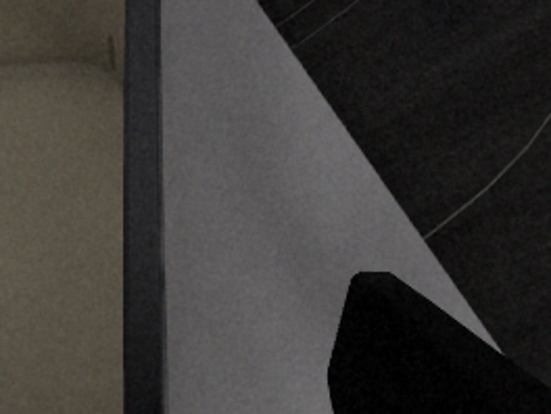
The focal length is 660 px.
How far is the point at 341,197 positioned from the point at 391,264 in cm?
4.2

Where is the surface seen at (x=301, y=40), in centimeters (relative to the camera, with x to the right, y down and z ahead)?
(3.6, -30.2, 124.8)

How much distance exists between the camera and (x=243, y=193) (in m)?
0.354

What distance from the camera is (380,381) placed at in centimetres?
9.1

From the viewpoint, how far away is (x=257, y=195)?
355 millimetres

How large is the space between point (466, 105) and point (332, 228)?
961mm

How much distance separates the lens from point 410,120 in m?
1.231

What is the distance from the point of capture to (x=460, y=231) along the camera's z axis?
1179mm

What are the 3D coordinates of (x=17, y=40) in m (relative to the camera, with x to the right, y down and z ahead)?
(-0.137, -0.089, 0.330)

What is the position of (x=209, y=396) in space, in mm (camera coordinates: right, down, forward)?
(-33, 91, 320)

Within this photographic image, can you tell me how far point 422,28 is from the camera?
129.3 cm

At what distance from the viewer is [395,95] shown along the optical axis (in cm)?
124.3

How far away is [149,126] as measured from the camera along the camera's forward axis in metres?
0.131

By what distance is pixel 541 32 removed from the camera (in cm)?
132.0
